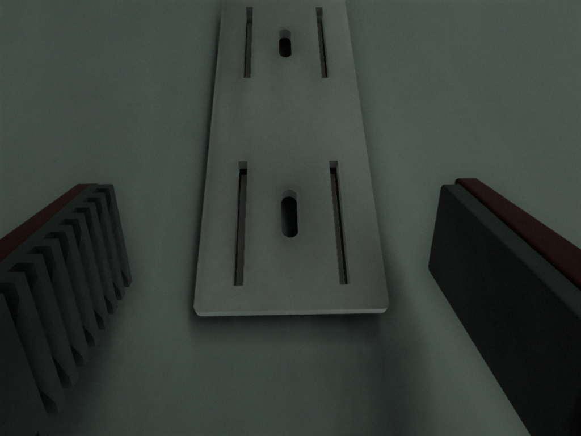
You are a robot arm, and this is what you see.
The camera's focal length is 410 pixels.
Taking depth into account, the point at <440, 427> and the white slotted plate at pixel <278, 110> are 84 millimeters apart.
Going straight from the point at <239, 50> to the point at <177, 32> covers 30 millimeters.
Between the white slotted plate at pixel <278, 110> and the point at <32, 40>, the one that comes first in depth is the white slotted plate at pixel <278, 110>.
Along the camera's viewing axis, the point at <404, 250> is 101 millimeters out.
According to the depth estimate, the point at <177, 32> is 140 millimeters from the camera.
